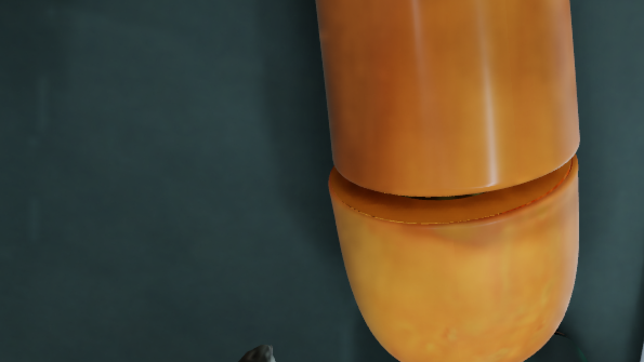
Prompt: In this picture, how far from the camera is the orange toy carrot at pixel column 465, row 292? No need to be exact. Say it as you would aloud.
Response: eighteen centimetres

Prompt: What distance separates the point at column 196, row 138 from the camera? No need to be exact. Say it as you would aloud.
Response: twenty-one centimetres

Prompt: Assess if the point at column 330, row 342 is at a larger distance from the camera than the point at column 391, row 119.
Response: yes

